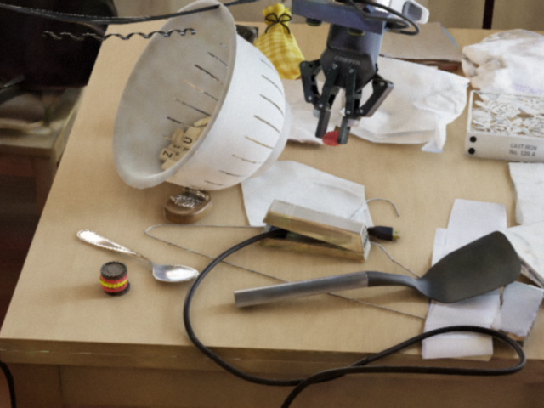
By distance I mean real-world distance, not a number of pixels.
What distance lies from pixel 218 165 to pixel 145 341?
0.918 ft

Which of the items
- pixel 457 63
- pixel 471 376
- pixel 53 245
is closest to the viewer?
pixel 471 376

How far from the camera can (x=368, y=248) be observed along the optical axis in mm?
1541

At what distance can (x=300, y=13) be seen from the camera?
1.61m

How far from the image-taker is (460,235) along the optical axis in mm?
1576

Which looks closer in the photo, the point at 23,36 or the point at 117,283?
the point at 117,283

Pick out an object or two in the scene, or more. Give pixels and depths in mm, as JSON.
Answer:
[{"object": "box", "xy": [332, 229], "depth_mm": 1520}, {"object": "black spatula", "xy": [477, 264], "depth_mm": 1474}, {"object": "openwork rectangular holder", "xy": [532, 147], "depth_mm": 1729}]

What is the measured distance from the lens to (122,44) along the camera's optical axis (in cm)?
205.3

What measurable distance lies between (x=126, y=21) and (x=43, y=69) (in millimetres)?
978

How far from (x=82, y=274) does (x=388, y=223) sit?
40.5 cm

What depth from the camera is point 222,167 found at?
1.56 metres

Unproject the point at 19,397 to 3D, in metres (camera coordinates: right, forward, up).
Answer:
(-0.299, 1.441, -0.229)

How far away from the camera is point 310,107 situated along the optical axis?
6.080ft

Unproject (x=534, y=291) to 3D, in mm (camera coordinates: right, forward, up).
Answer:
(310, 1450, -103)

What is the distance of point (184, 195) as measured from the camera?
160.9 centimetres

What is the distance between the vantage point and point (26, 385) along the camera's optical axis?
143.0 cm

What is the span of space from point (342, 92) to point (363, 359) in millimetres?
604

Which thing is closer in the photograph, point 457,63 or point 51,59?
point 457,63
